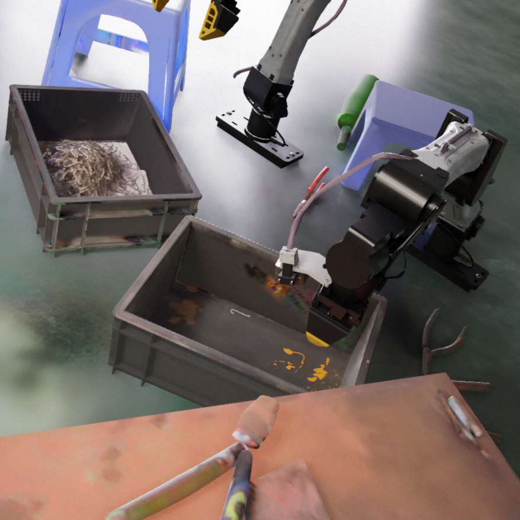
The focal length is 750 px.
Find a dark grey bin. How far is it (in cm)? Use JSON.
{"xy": [115, 107], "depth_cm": 140.9}
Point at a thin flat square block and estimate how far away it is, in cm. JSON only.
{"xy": [283, 510], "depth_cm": 72.8}
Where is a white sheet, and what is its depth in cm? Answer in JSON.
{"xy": [129, 172], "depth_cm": 139.5}
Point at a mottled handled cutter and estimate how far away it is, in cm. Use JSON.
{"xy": [180, 489], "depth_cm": 70.5}
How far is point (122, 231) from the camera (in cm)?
122.6
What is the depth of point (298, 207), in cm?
144.1
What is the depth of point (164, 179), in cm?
132.6
